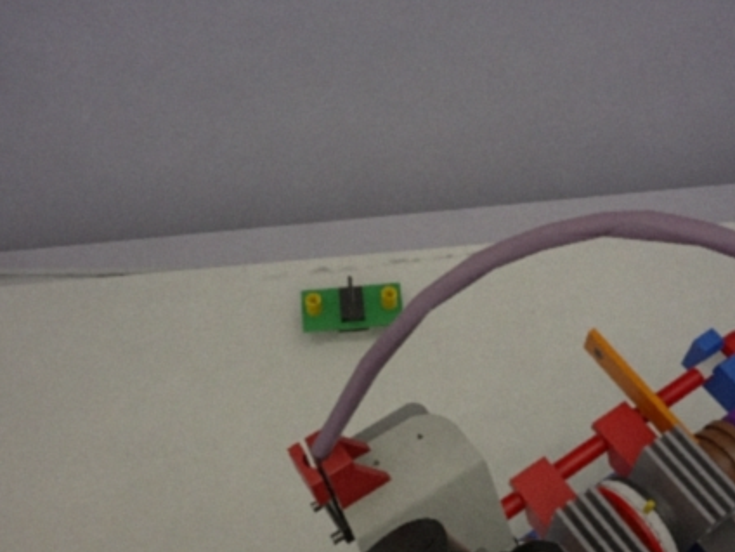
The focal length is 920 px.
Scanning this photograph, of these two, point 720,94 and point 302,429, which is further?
point 720,94

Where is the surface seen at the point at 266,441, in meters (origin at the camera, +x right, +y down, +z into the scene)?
(-0.080, 0.131, 0.726)

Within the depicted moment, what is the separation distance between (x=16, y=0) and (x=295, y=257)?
35.5cm

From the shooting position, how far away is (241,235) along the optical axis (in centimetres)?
89.0

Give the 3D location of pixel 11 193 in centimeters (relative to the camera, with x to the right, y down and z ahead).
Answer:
(-31.3, -7.2, 81.4)

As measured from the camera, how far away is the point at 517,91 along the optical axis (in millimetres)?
763

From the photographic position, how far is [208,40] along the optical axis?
0.69 metres

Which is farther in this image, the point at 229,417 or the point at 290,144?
the point at 290,144

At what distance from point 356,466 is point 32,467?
1.546ft

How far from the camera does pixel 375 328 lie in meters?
0.78

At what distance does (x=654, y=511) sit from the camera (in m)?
0.49

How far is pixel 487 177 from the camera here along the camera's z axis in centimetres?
85.5

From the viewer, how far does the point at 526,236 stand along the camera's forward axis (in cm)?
26.7

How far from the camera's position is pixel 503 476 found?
0.70 meters

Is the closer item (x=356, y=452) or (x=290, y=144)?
(x=356, y=452)

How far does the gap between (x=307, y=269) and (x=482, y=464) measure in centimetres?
48.4
